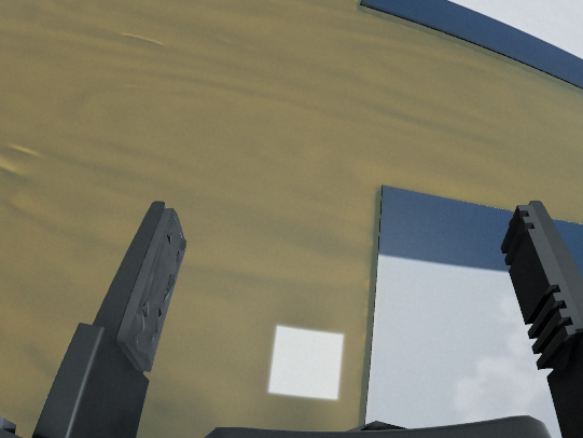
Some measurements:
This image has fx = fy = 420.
Operator: Compute the depth of the white placemat at [487, 5] in camera coordinates.
(A) 161 centimetres
(B) 75 centimetres
(C) 35 centimetres
Robot: C
Operator: camera to pixel [494, 277] distance pls
(A) 48 centimetres
(B) 24 centimetres
Robot: B
Operator: From the camera's point of view, is pixel [481, 406] more than 50 centimetres away?
(A) Yes
(B) No
Robot: B
Operator: whats closer to the camera pixel [527, 59] or pixel [453, 342]
(A) pixel [527, 59]
(B) pixel [453, 342]
Robot: B
